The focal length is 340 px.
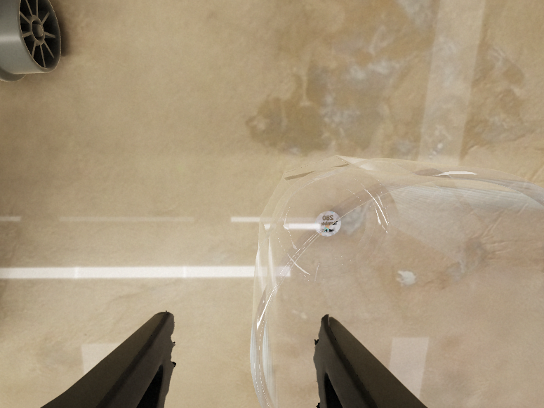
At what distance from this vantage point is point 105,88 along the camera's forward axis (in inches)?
5.38

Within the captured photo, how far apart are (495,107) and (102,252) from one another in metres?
0.195

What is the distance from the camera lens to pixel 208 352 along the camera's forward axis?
17.9 cm

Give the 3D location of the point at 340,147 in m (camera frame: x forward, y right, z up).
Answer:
(0.156, 0.031, 0.026)

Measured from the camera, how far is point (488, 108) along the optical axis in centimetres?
16.0

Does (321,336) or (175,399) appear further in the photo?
(175,399)

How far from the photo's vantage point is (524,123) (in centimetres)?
16.4

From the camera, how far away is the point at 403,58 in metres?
0.149

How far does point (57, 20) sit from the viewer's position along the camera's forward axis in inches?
5.01

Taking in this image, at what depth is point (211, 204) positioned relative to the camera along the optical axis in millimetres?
156

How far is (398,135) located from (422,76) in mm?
27

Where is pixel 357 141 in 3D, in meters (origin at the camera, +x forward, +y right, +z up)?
(0.157, 0.039, 0.029)

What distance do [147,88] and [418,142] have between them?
124 millimetres

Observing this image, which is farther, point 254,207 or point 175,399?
point 175,399

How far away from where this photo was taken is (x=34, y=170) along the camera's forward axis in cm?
14.2

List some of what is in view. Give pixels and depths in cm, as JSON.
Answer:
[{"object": "grey wire dish rack", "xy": [20, 28], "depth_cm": 10.0}]

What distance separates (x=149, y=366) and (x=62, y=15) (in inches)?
5.38

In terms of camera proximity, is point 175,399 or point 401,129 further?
point 175,399
